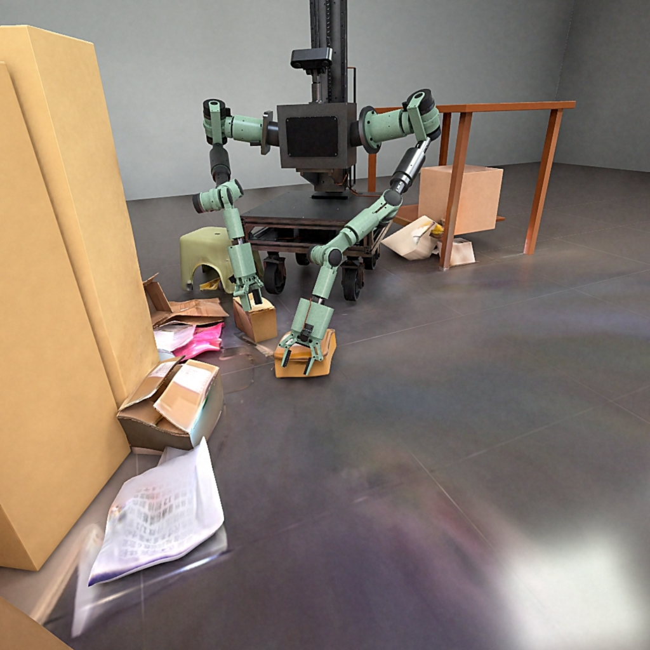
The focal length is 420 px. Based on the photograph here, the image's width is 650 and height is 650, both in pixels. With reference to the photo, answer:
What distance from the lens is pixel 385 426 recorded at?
105.8cm

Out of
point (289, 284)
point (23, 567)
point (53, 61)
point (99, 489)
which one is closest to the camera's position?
point (53, 61)

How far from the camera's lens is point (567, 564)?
728 mm

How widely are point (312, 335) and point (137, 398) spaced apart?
0.47 m

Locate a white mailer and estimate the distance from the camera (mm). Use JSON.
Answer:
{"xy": [143, 519], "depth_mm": 798}

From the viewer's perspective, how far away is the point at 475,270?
204.9 cm

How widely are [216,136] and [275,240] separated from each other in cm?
47.3

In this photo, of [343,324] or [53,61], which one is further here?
[343,324]

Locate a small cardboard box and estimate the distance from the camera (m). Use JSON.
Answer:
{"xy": [167, 391], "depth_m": 0.967}

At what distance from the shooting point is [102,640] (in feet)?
2.11

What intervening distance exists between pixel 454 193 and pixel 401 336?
2.683 ft

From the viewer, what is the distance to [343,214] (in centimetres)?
159.2

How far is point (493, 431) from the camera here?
1.03 metres

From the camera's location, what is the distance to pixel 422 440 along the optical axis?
1.01m

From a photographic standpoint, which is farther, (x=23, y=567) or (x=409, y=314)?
(x=409, y=314)

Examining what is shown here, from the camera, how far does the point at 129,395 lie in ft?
3.16

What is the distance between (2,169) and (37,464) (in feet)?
1.62

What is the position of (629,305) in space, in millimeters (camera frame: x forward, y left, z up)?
(1649, -1208, 77)

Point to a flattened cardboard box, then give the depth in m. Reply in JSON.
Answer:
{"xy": [204, 313], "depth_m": 1.558}

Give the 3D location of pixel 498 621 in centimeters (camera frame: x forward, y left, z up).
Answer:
(65.0, -27.2, -46.5)
